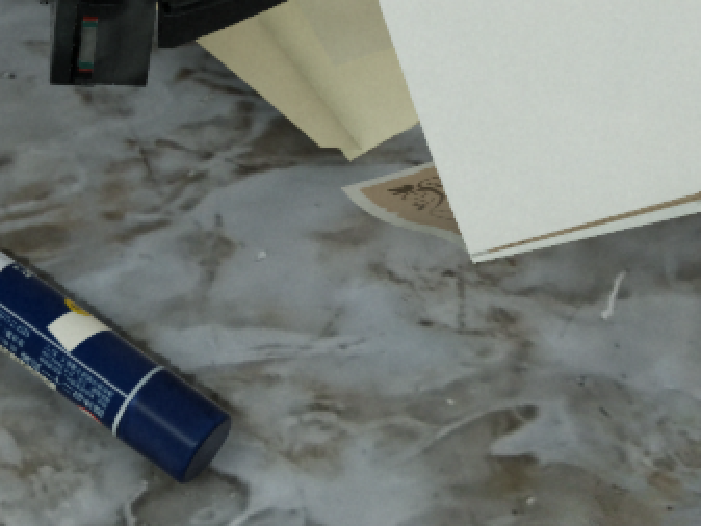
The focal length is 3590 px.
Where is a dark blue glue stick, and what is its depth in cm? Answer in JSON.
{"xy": [7, 310], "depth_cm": 108.6}
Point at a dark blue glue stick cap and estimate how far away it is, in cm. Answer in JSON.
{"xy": [179, 414], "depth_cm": 107.0}
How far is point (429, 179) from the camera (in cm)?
105.2
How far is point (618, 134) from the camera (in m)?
0.961
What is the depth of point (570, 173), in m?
0.956
